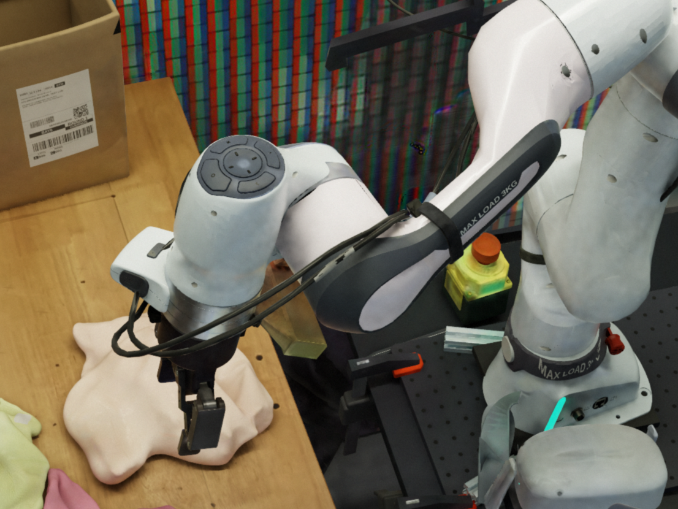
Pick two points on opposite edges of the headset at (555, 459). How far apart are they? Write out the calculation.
Physical size ≈ 22.8 cm
Opposite edges: (478, 458), (664, 461)
Size in the image = sqrt((664 - 478)^2 + (461 - 458)^2) = 186 px
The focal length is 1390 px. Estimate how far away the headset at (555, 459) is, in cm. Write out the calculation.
Distance = focal length * physical size / size in the image = 1390 * 22.8 / 186 = 170.4 cm
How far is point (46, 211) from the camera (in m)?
2.00
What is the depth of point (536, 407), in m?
1.76
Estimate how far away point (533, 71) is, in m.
1.18
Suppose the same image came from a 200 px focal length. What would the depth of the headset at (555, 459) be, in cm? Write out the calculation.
Distance = focal length * physical size / size in the image = 200 * 22.8 / 186 = 24.5 cm
